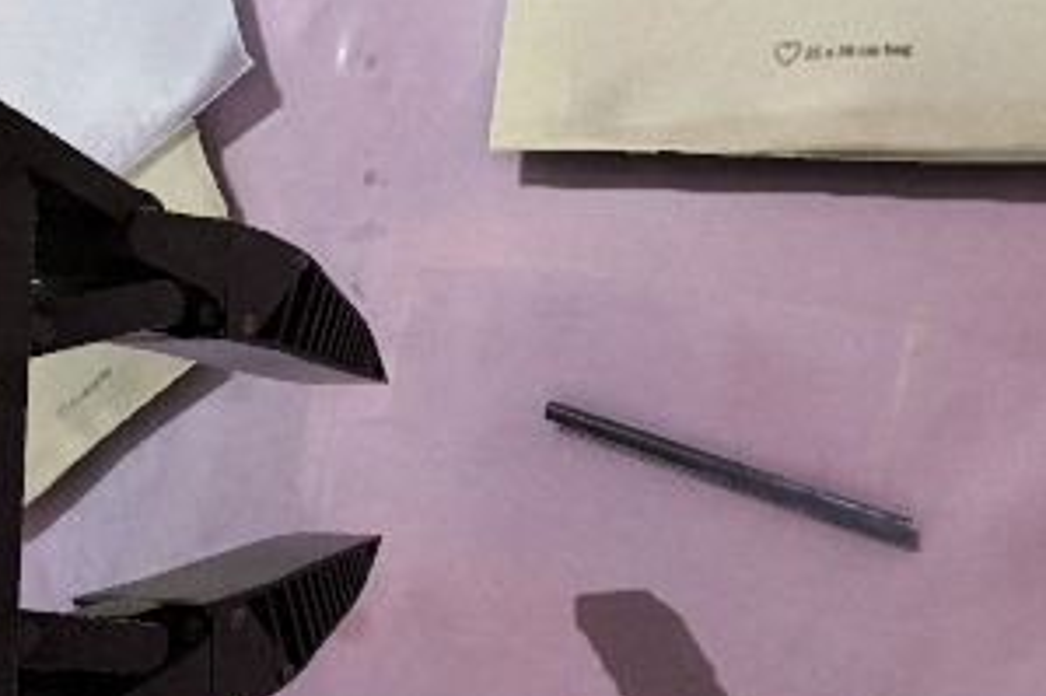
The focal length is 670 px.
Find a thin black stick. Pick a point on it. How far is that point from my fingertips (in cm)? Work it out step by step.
Where the fingertips would meet: at (339, 458), depth ≈ 18.3 cm
Thin black stick: at (610, 431), depth ≈ 25.7 cm
Ahead = object depth - fingertip depth = 25.7 - 18.3 = 7.4 cm
Right of the fingertips ≈ 7.3 cm
Down from the fingertips ≈ -0.5 cm
Distance = √(ahead² + right² + down²) = √(7.4² + 7.3² + (-0.5)²) = 10.4 cm
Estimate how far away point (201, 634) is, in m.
0.117
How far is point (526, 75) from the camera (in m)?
0.265
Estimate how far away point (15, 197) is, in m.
0.071
